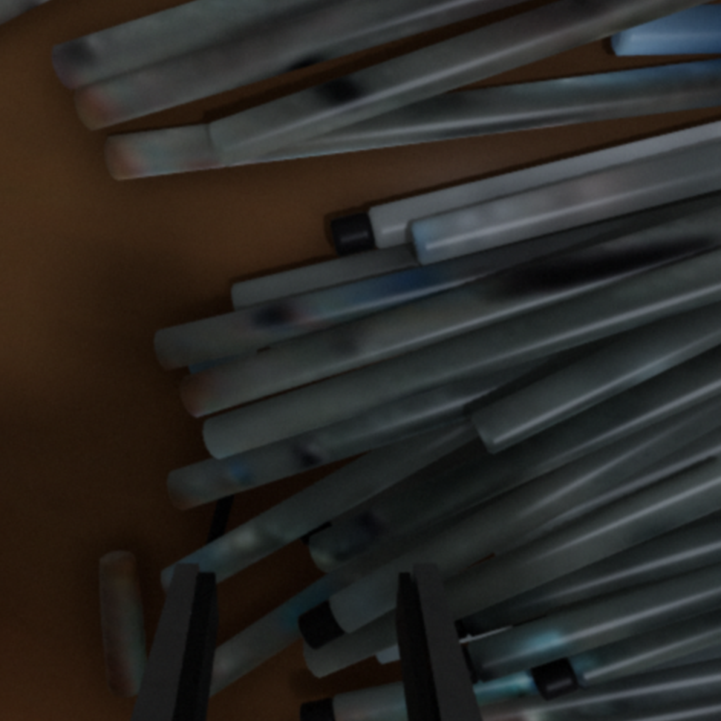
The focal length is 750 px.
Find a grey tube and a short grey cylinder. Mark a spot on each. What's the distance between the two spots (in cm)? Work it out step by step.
Grey tube: at (499, 648), depth: about 17.0 cm
Short grey cylinder: at (127, 645), depth: about 19.0 cm
Difference across the image: about 9.0 cm
Depth difference = 19.0 - 17.0 = 2.0 cm
Distance = sqrt(difference across the image^2 + depth difference^2) = sqrt(9.0^2 + 2.0^2) = 9.2 cm
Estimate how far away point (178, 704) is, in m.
0.11
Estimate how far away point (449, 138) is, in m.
0.16
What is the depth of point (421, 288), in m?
0.16
